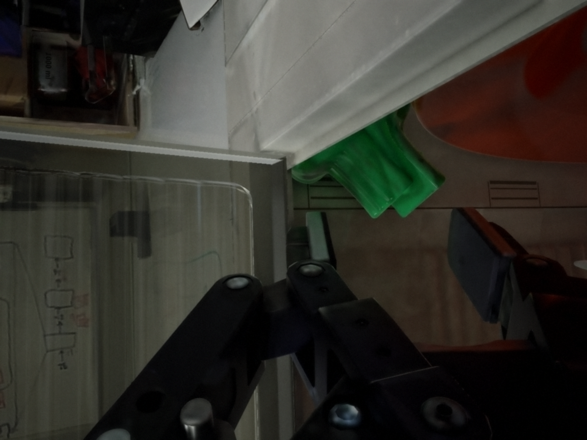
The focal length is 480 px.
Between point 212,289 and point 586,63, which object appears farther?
point 586,63

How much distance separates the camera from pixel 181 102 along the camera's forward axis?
4.566ft

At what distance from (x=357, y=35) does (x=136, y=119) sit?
6.524ft

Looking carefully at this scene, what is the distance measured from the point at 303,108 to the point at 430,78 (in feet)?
0.12

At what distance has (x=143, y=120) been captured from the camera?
6.040ft

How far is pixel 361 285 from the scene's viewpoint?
218mm

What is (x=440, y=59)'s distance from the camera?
0.304ft

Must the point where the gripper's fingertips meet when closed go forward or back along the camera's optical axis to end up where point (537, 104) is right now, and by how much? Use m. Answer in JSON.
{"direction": "forward", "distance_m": 0.021}

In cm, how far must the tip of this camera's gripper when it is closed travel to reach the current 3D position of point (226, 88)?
8.7

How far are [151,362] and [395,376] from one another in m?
0.04

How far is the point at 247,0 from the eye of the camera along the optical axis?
0.551ft

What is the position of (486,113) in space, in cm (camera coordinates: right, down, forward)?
(7.3, -4.0, 18.3)

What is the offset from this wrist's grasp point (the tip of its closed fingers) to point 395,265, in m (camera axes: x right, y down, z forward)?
(0.016, 0.015, 0.057)

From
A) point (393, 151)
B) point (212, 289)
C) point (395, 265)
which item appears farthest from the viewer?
point (395, 265)

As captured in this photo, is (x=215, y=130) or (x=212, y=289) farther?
(x=215, y=130)

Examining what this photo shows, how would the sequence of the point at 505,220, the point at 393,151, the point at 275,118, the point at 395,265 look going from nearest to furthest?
the point at 275,118
the point at 393,151
the point at 395,265
the point at 505,220

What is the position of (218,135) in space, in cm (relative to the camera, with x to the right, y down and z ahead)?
(-17.6, -19.7, 113.3)

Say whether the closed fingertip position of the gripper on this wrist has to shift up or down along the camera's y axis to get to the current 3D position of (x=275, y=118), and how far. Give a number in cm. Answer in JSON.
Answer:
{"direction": "up", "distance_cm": 3.6}

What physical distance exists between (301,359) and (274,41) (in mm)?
91

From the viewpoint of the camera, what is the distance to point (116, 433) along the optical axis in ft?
0.24

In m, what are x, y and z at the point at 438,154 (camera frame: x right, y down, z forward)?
(0.070, -0.032, 0.234)

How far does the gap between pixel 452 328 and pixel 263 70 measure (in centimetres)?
15.4

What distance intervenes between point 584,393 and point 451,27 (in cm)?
6.1

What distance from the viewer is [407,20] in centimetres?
8.4

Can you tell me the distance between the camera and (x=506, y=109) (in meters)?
0.19

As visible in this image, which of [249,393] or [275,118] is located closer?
[249,393]

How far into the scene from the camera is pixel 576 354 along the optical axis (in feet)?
0.27
